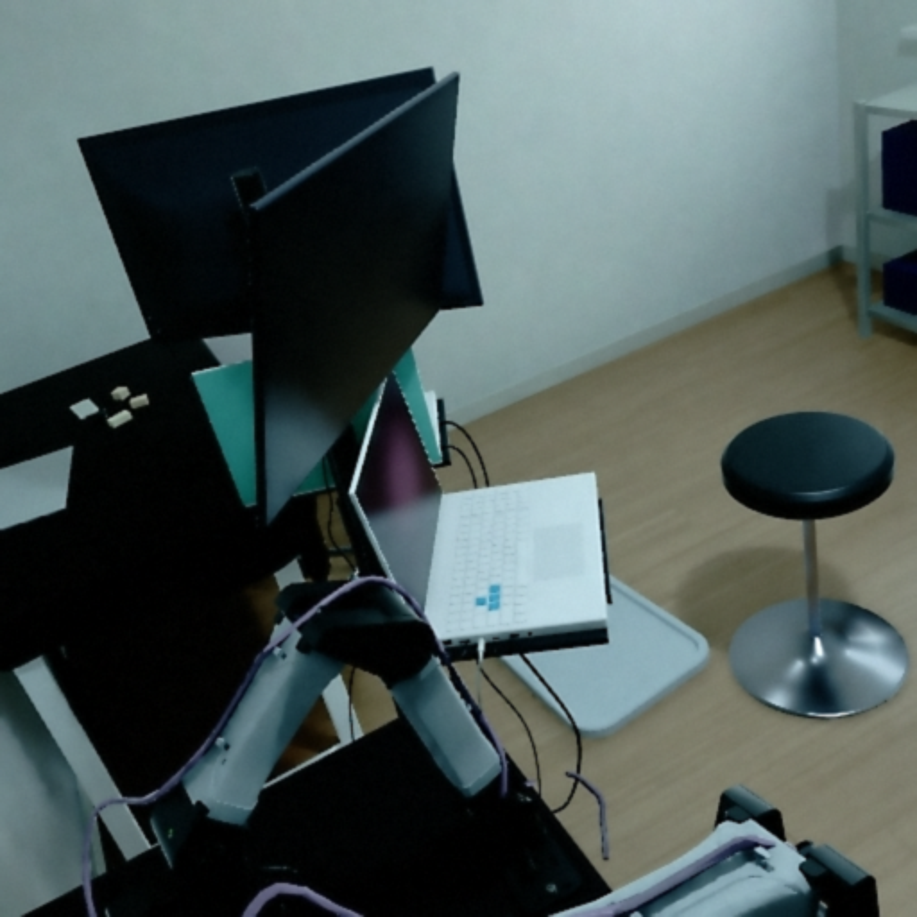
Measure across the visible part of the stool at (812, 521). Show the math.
Real size ≈ 65.0 cm
Edge pixels: (807, 412), (822, 717)
Size in the image = √((822 - 807)² + (717 - 412)²) = 305 px
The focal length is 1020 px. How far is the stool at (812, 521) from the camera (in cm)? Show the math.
Distance = focal length · real size / size in the image = 1020 · 65.0 / 305 = 217.4 cm
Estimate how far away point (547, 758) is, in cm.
222.2
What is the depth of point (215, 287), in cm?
165.2
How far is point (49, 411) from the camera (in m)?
2.608
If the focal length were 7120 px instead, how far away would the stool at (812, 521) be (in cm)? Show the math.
Distance = focal length · real size / size in the image = 7120 · 65.0 / 305 = 1517.4 cm
